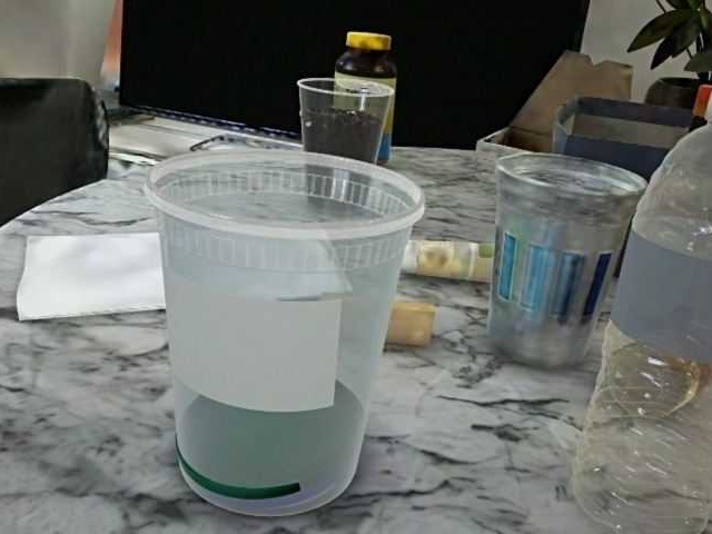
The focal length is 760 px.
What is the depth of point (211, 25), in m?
1.528
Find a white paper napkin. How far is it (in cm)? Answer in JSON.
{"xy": [62, 273], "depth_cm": 54.2}
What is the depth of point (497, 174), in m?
0.471
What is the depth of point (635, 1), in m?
1.482
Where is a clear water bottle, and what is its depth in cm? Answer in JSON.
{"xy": [661, 416], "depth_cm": 31.3}
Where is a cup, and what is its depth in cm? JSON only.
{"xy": [563, 241], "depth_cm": 44.7}
